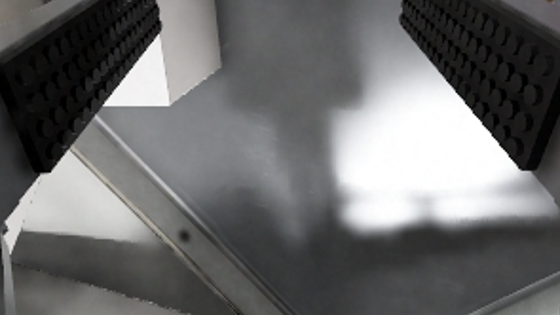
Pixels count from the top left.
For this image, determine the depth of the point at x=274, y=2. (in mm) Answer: The range from the camera to the point at x=274, y=2 is 224 mm.
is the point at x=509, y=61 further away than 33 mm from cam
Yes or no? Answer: Yes.
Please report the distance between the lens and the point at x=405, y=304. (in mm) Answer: The point at x=405, y=304 lies at roughly 305 mm from the camera.
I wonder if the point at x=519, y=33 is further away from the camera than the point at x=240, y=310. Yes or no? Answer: No.
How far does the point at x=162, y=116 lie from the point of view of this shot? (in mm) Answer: Relative to the camera, the point at x=162, y=116 sits at a depth of 268 mm.
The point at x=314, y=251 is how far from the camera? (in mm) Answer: The point at x=314, y=251 appears at a camera distance of 297 mm.
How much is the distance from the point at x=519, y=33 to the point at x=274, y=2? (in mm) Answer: The point at x=274, y=2 lies at a distance from the point at x=519, y=33 of about 183 mm.
